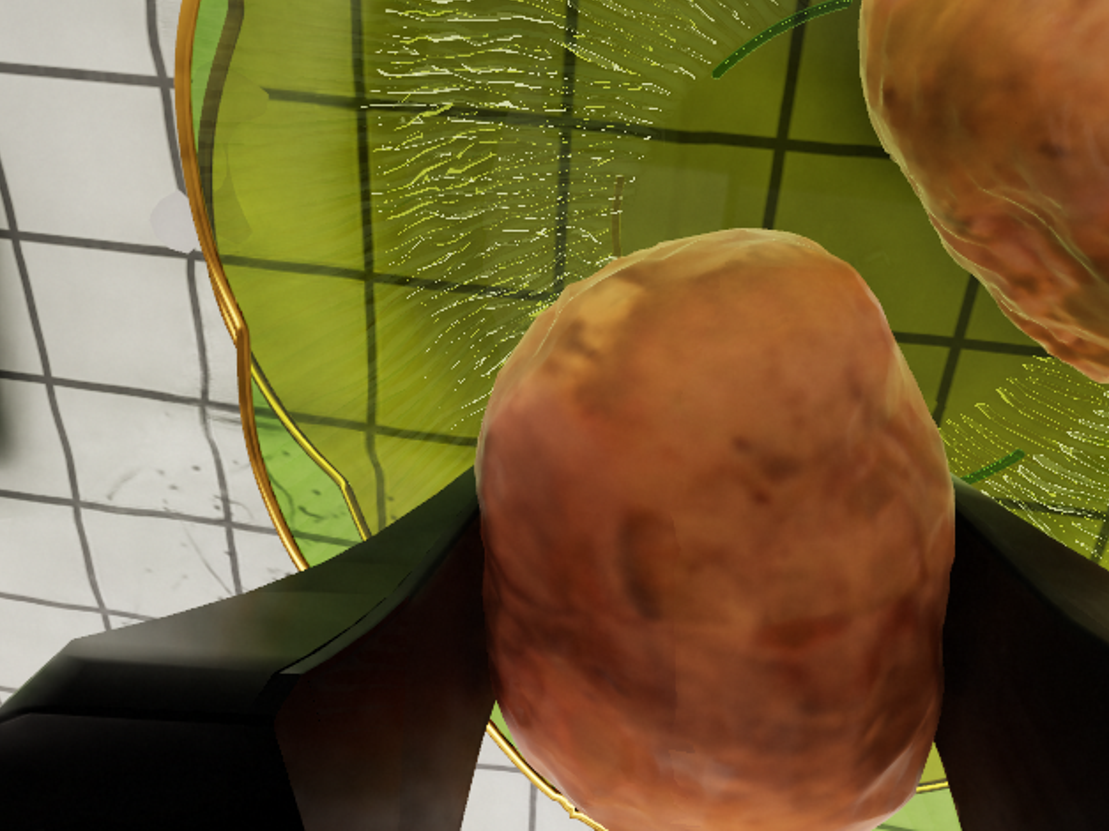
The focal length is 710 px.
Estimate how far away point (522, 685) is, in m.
0.085
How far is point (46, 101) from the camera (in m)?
0.168
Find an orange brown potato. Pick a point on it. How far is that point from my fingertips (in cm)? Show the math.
Where the fingertips would meet: pixel (705, 494), depth: about 11.7 cm
Orange brown potato: pixel (717, 683), depth: about 7.0 cm
Ahead = object depth - fingertip depth = 7.0 - 11.7 = -4.7 cm
Right of the fingertips: about -0.4 cm
Down from the fingertips: about 1.3 cm
Straight-line distance = sqrt(ahead^2 + right^2 + down^2) = sqrt((-4.7)^2 + (-0.4)^2 + 1.3^2) = 4.9 cm
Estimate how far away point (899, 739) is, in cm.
7.7
